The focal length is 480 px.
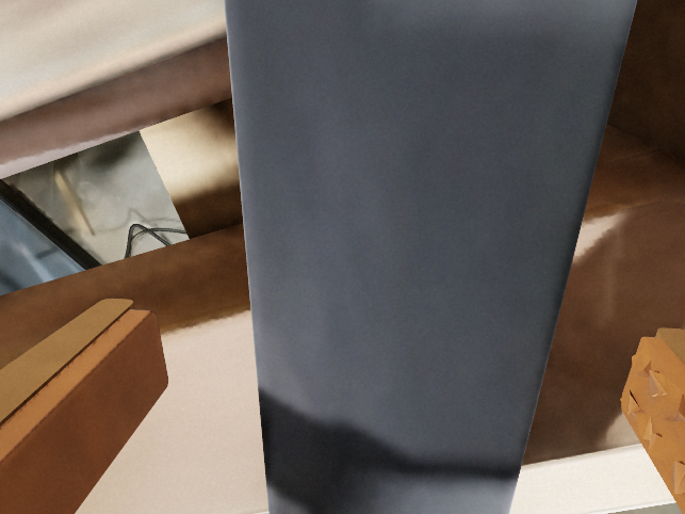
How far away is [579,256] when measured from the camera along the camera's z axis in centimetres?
15.3

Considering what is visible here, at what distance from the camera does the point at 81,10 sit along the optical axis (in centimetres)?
6.8

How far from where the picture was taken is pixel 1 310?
39.6cm

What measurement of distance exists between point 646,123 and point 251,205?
0.803 ft

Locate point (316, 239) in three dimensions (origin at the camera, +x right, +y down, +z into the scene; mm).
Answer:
(-3, -2, 53)

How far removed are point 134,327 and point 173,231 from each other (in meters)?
1.253

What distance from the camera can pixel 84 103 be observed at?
88 millimetres

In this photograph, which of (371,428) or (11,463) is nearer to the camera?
(11,463)

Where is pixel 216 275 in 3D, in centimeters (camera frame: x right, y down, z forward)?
(-6.9, 1.1, 28.2)

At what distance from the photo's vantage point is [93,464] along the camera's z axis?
5.4 centimetres

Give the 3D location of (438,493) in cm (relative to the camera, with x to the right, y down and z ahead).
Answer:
(1.4, 3.4, 6.7)

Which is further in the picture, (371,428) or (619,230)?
(619,230)

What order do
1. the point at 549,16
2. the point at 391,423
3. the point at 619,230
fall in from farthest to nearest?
the point at 619,230 → the point at 391,423 → the point at 549,16

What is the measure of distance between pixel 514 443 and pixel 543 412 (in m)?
0.044

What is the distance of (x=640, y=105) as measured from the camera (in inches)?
8.93

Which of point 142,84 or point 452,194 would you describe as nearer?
point 452,194

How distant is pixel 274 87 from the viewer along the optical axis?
4.7 centimetres

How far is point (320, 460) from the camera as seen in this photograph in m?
0.067

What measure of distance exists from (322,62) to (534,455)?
8.2 centimetres

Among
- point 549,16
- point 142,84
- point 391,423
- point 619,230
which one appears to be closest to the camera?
point 549,16

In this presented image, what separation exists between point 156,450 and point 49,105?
0.104 m

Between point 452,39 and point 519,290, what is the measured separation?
0.088 ft

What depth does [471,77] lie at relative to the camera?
0.044m
